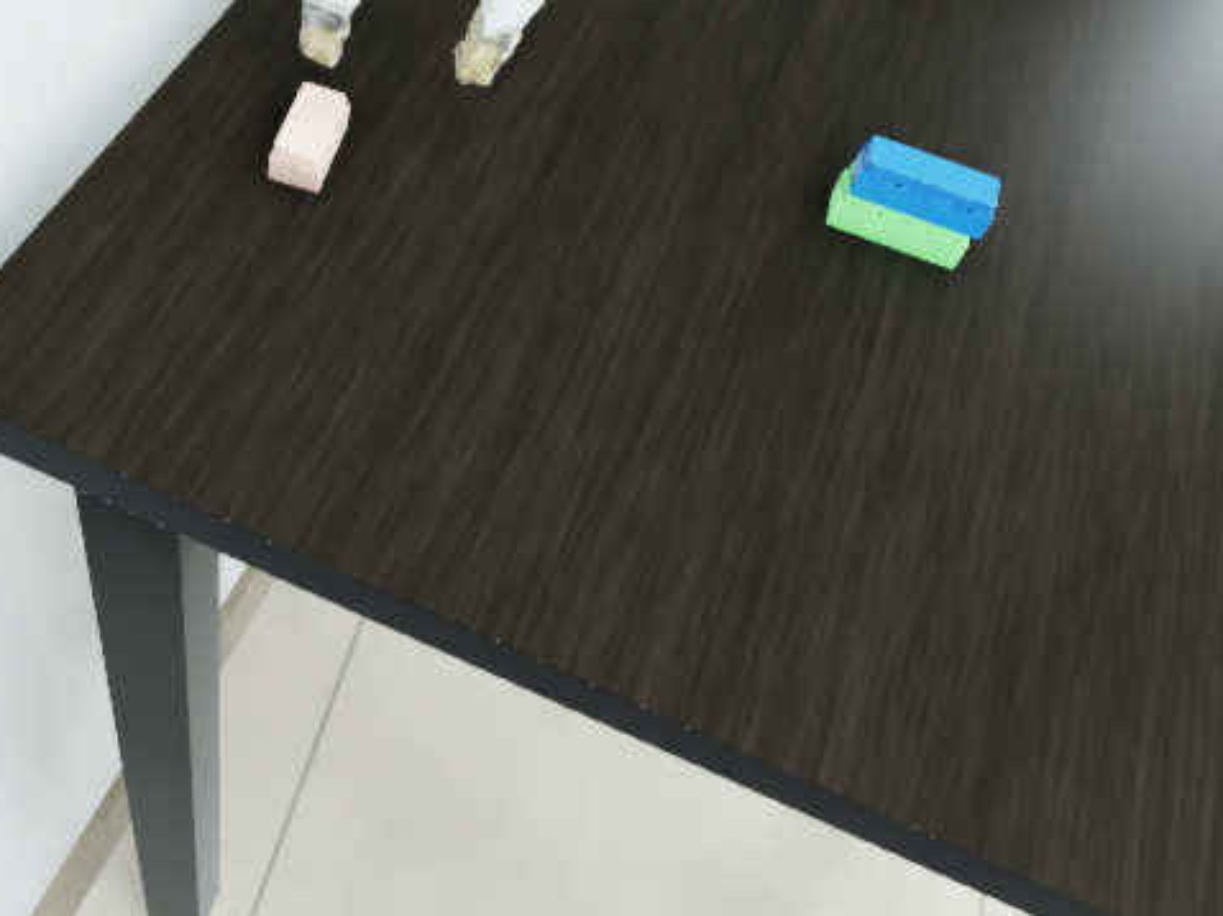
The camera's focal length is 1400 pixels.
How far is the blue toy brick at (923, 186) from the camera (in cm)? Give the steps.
Actual size ≈ 5.7 cm
Endpoints: (855, 162), (992, 210)
Size in the image = √((992 − 855)² + (210 − 162)²) = 145 px
Distance from the camera = focal length × actual size / size in the image = 1400 × 5.7 / 145 = 55.0 cm
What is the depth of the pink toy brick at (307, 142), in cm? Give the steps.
Actual size ≈ 4.0 cm
Endpoints: (289, 184), (330, 89)
Size in the image = √((330 − 289)² + (184 − 89)²) = 103 px
Distance from the camera = focal length × actual size / size in the image = 1400 × 4.0 / 103 = 54.4 cm
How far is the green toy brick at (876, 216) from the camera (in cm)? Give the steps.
Actual size ≈ 5.9 cm
Endpoints: (834, 189), (953, 266)
Size in the image = √((953 − 834)² + (266 − 189)²) = 142 px
Distance from the camera = focal length × actual size / size in the image = 1400 × 5.9 / 142 = 58.2 cm
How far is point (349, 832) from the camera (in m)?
1.141
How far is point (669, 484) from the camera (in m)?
0.486
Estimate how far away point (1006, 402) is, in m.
0.545
